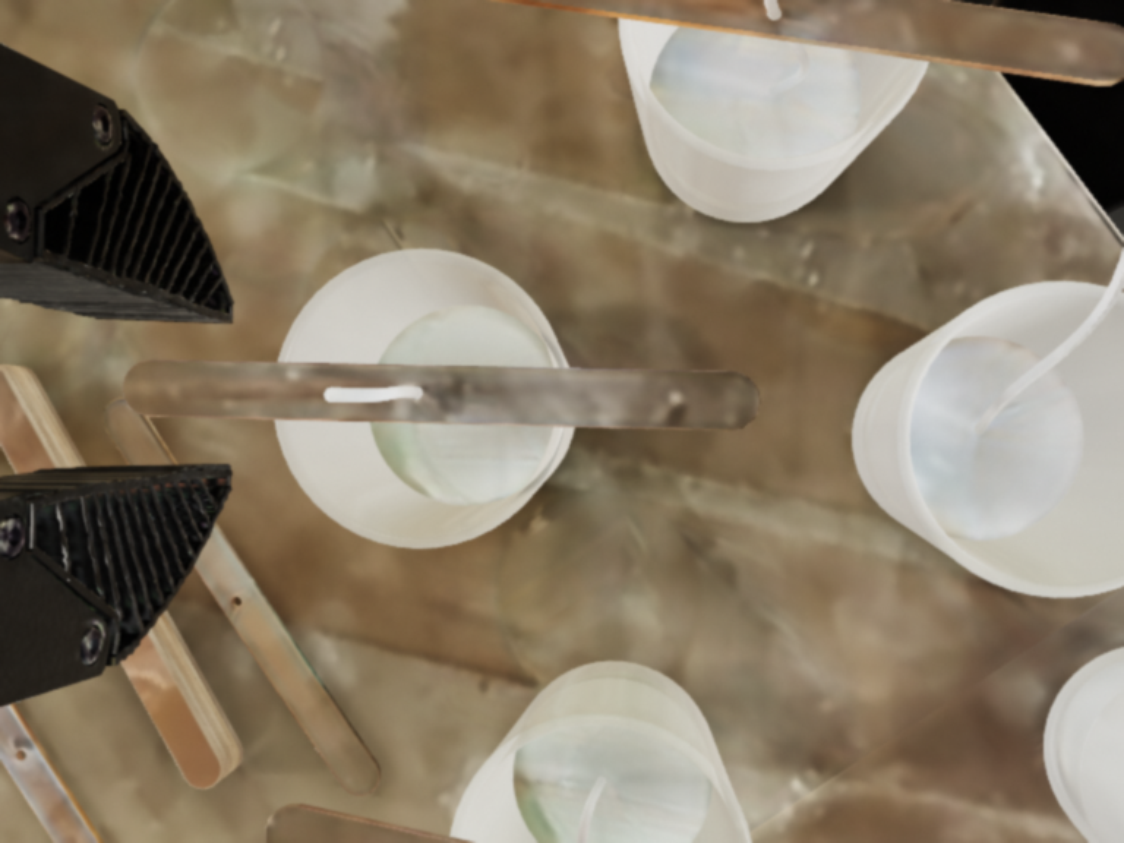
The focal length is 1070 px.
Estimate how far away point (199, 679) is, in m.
0.272
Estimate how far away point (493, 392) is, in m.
0.195
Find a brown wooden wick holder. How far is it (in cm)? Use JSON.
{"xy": [354, 780], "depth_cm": 26.9}
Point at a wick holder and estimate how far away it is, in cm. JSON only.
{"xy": [163, 687], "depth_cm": 26.2}
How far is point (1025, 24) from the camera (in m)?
0.186
